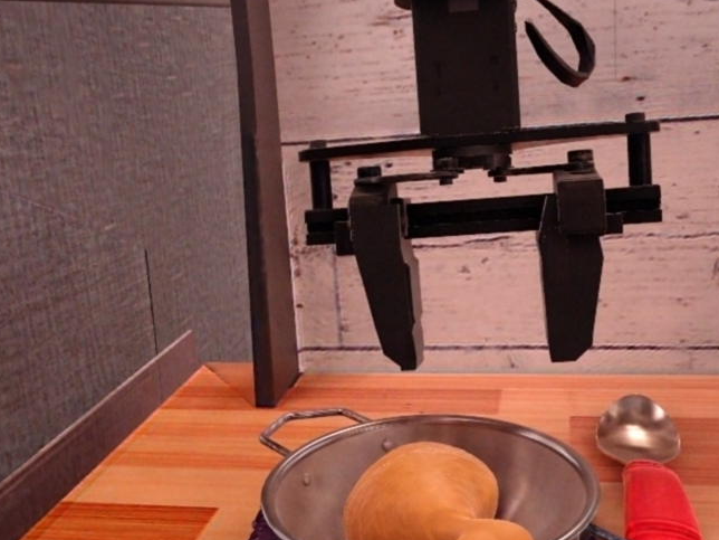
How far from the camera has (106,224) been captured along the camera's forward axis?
0.525 meters

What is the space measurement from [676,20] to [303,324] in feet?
0.730

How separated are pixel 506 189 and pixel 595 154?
0.139 ft

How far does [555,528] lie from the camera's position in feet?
0.887

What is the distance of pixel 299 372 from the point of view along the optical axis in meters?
0.472

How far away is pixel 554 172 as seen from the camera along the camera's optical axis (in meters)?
0.267

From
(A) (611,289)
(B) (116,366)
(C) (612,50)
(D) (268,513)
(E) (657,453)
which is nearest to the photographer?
(D) (268,513)

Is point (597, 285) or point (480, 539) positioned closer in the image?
point (480, 539)

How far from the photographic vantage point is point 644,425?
1.212 ft

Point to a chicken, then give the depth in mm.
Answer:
(404, 490), 240 mm

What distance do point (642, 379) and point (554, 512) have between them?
0.173m

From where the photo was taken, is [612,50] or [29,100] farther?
[29,100]

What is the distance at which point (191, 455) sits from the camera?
38.5cm

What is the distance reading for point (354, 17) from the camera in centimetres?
42.1

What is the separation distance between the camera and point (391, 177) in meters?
0.254

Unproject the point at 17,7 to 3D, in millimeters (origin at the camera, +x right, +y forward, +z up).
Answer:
(-167, 443, 128)

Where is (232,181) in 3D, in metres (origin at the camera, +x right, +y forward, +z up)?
(-0.101, 0.730, 0.071)

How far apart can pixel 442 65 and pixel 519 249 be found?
0.627ft
